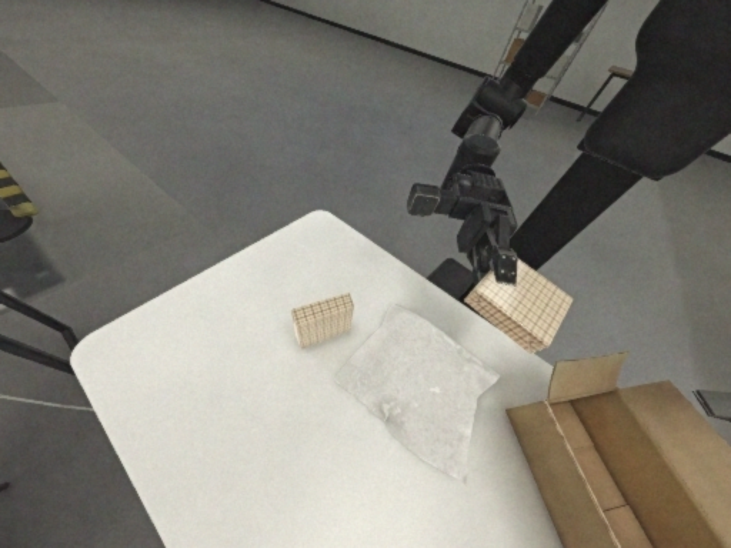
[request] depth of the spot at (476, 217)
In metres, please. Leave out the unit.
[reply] 0.368
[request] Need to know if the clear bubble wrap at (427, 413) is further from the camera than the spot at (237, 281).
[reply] No.
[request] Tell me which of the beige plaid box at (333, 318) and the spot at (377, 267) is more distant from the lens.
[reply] spot at (377, 267)
